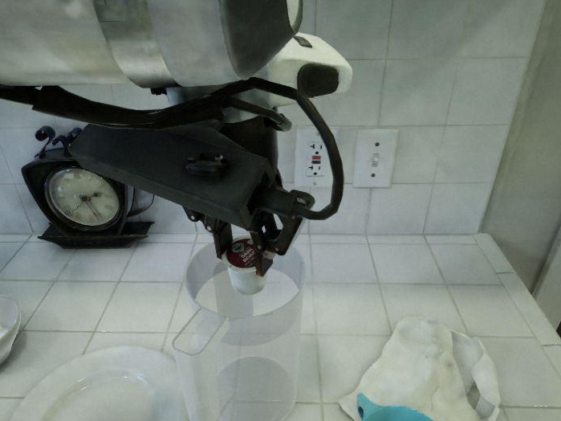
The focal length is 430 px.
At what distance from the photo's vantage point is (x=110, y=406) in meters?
0.530

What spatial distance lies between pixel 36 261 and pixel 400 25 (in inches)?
29.30

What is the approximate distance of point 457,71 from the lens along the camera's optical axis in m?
0.681

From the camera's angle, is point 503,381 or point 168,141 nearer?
point 168,141

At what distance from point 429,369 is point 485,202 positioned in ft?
1.291

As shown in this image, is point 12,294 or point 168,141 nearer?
point 168,141

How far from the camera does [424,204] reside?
81.1 centimetres

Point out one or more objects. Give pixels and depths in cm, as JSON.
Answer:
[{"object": "black clock", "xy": [87, 202], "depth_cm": 75.9}]

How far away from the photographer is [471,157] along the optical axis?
760 mm

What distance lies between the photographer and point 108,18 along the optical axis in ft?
0.506

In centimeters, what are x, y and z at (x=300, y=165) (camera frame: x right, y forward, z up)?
(3.5, 76.6, 8.1)

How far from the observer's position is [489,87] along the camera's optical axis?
2.278ft

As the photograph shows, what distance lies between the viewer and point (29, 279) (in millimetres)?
745

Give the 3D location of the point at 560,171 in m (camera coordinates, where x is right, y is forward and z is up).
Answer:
(0.503, 0.783, 0.070)

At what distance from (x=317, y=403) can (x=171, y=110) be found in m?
0.445

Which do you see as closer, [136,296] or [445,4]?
[445,4]

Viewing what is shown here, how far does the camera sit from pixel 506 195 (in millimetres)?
812

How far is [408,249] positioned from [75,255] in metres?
0.625
